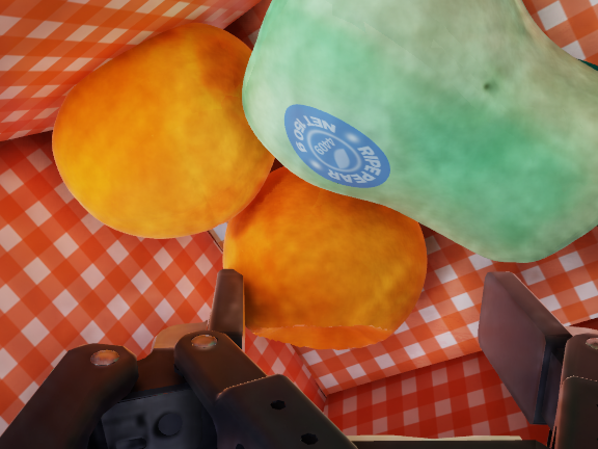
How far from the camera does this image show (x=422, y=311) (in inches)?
7.73

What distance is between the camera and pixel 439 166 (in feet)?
0.40

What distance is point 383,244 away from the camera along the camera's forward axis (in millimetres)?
157

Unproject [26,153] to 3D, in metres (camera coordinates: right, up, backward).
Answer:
(-0.070, 0.018, -0.159)

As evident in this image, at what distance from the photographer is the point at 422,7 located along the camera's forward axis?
0.10 meters

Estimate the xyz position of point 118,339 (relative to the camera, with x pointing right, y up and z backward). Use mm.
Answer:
(-47, -30, -163)

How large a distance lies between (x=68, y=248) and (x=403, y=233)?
86 mm

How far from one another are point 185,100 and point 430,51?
5.5 cm

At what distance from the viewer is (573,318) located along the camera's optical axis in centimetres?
18.8

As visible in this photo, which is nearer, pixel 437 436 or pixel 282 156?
pixel 282 156

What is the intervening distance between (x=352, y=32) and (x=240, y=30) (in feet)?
0.23

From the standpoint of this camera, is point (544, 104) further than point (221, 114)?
No

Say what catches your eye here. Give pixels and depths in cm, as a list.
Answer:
- plush orange (146,125): 13.5 cm
- green plush toy (474,106): 11.3 cm

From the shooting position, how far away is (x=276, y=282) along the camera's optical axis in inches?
6.07

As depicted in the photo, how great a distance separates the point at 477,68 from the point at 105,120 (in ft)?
0.25

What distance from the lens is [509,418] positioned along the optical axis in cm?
17.9

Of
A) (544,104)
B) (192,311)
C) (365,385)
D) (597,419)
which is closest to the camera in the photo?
(597,419)

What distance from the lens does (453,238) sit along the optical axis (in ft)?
0.45
